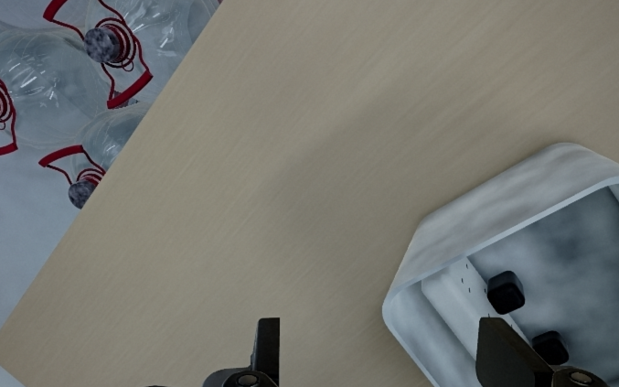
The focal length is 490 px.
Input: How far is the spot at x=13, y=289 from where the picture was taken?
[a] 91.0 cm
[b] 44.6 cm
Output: a
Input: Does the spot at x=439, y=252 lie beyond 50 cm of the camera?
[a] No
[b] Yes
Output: a
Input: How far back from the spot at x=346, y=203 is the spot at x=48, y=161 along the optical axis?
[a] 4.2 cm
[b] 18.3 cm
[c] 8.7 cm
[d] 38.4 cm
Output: d
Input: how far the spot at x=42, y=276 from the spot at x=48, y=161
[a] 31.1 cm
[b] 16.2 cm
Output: a
